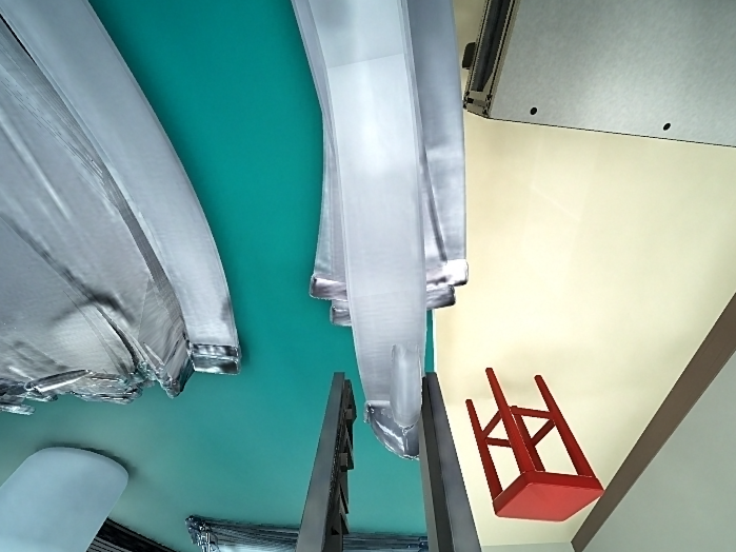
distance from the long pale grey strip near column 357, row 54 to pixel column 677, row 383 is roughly 203 cm
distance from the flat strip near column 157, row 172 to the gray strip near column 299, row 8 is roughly 7 cm
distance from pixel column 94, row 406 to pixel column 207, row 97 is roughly 21 cm
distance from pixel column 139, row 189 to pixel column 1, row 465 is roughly 29 cm
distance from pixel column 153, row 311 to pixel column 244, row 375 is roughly 7 cm
